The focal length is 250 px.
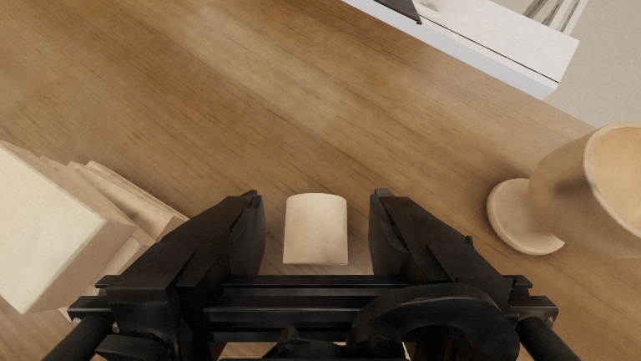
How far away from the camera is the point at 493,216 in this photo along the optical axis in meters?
0.131

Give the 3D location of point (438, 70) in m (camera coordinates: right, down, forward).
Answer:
(0.082, -0.076, 0.170)

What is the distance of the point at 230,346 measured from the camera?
115 millimetres

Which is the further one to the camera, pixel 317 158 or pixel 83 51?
pixel 83 51

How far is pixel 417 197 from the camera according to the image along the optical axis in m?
0.139

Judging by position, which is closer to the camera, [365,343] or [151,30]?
[365,343]

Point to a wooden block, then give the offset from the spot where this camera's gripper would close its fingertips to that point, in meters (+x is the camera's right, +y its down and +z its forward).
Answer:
[133, 204], offset (-0.080, -0.002, 0.010)

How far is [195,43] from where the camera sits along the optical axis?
177 millimetres

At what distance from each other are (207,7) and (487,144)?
224 millimetres

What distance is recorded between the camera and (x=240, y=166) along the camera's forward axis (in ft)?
0.477

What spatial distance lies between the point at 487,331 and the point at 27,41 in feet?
0.989

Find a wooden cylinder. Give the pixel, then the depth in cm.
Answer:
(328,229), 10.5 cm

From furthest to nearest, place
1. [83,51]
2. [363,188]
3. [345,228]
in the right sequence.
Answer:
[83,51], [363,188], [345,228]

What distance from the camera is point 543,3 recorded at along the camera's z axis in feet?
1.535

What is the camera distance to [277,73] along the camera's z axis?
168mm

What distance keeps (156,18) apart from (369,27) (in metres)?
0.160

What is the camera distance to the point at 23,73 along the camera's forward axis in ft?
0.550

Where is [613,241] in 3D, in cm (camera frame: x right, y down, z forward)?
(9.9, 2.1, 8.3)

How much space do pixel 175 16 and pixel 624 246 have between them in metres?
0.277
